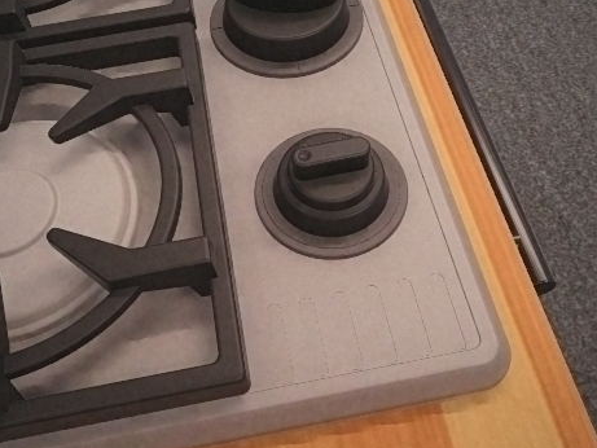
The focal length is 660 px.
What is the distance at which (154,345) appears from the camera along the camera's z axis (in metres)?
0.186

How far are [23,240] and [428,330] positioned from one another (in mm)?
120

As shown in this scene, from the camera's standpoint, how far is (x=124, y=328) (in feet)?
0.619

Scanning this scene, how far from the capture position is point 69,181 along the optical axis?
207mm

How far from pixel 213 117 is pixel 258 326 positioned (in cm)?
7.8

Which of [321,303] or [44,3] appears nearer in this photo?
[321,303]

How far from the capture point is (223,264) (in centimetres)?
18.6

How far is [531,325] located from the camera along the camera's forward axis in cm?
19.7

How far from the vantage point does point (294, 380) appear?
0.180 meters

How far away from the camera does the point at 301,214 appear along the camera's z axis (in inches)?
7.65

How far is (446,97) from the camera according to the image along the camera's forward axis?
9.49 inches

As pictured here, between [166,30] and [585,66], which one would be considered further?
[585,66]

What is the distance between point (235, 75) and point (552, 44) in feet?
2.773

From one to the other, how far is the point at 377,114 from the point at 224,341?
9.6 centimetres

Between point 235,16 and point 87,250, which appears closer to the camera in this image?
point 87,250

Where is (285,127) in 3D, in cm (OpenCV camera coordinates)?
(-0.4, -3.3, 22.2)

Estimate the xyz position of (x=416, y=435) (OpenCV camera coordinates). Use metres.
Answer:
(0.032, 0.058, 0.183)
